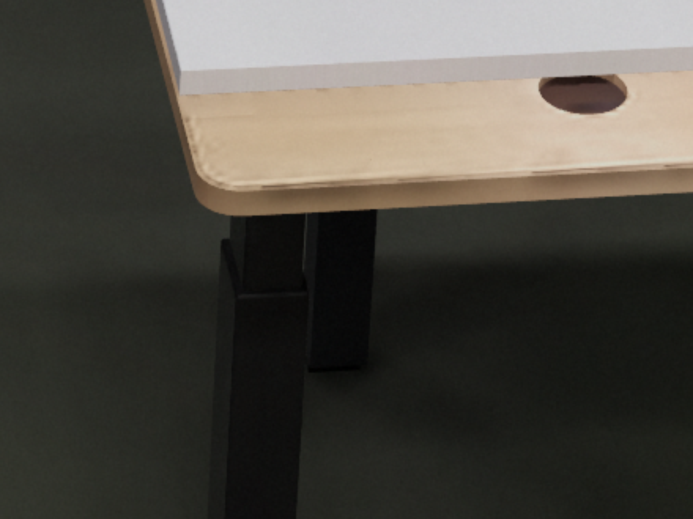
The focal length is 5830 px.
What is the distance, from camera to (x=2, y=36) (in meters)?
4.794

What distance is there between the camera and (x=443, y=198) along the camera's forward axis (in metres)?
3.493

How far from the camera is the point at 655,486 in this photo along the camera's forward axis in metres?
4.338

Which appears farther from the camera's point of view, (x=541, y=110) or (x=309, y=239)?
(x=309, y=239)

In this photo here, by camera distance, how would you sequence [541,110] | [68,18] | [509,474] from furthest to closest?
1. [68,18]
2. [509,474]
3. [541,110]

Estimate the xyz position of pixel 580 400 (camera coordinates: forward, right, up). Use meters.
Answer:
(4.422, 0.177, -0.107)

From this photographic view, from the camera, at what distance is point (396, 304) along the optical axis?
14.806 feet

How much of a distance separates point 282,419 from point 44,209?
710 mm

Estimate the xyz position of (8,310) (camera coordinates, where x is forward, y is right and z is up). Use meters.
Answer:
(4.479, -0.259, -0.039)

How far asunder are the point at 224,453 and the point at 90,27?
0.929 metres

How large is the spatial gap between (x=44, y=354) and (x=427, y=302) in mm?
306

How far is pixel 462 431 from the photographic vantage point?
14.376 ft

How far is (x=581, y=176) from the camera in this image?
3501 millimetres

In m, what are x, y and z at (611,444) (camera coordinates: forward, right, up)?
(4.379, 0.199, -0.139)

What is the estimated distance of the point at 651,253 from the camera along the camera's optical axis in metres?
4.587

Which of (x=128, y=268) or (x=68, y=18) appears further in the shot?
(x=68, y=18)

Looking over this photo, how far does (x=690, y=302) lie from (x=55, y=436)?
528 millimetres

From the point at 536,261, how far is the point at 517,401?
0.187 metres

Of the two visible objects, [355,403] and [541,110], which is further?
[355,403]

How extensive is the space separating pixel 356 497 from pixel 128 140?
0.495m

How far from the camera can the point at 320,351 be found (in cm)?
441.7

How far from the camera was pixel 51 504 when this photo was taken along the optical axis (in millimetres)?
4283

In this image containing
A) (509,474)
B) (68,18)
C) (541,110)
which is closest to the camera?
(541,110)
